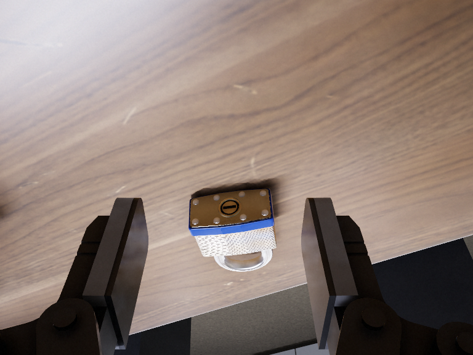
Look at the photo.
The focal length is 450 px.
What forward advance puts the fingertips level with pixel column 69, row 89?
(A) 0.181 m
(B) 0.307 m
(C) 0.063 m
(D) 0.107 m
D

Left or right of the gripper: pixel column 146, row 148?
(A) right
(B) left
B

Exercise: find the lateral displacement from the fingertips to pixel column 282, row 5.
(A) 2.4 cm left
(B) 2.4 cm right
B

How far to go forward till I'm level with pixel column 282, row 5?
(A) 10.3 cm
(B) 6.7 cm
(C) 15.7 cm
A

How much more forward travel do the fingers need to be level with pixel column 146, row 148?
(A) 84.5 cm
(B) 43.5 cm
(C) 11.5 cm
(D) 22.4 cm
C

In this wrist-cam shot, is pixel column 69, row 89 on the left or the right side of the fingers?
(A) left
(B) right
A

